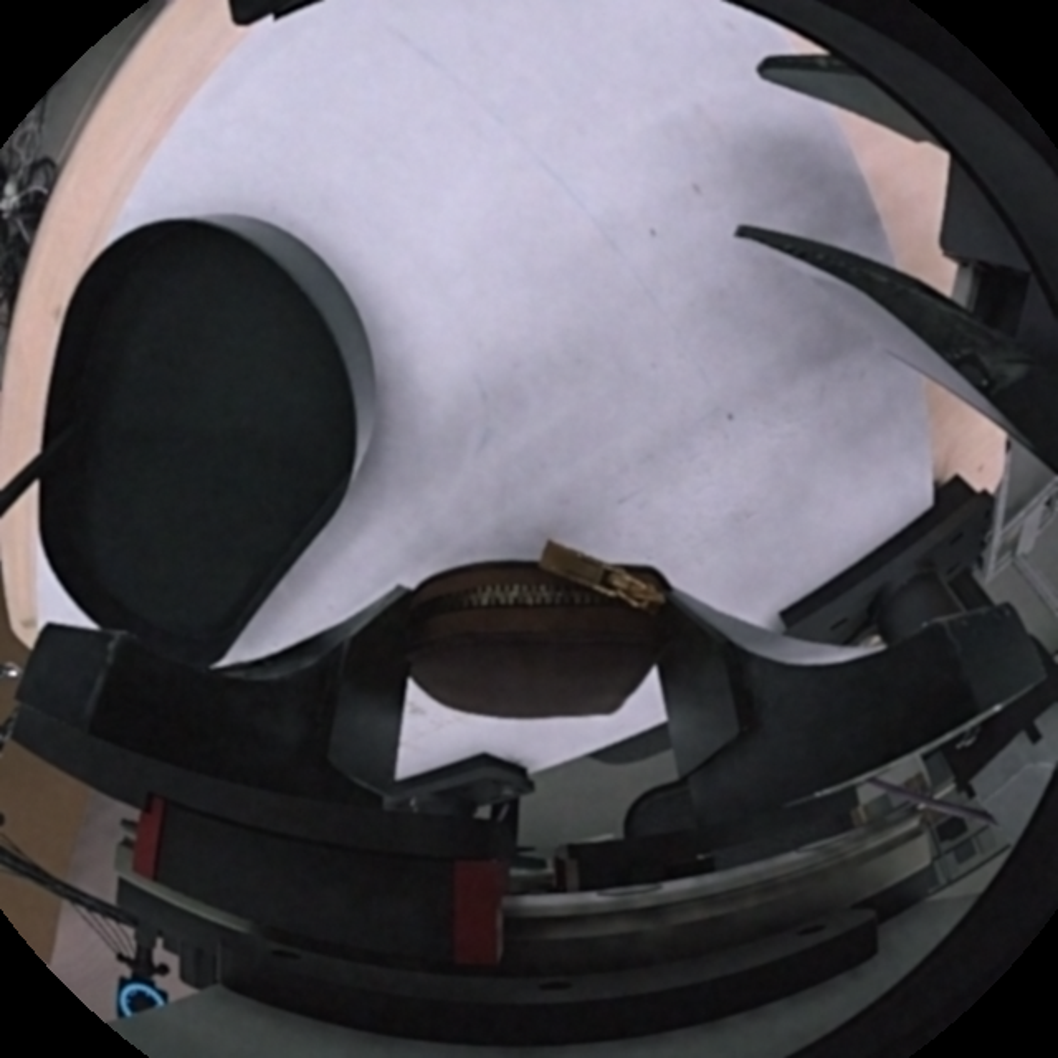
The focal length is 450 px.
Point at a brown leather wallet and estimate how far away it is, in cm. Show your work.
Position in the image: (559, 652)
Endpoints: (406, 629), (667, 629)
Size in pixels = 667 - 406 = 261 px
Physical size ~ 7.7 cm
Distance from the camera = focal length * physical size / size in pixels = 450 * 7.7 / 261 = 13.3 cm
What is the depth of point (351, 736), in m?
0.086
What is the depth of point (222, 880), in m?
0.021
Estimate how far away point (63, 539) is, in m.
0.184
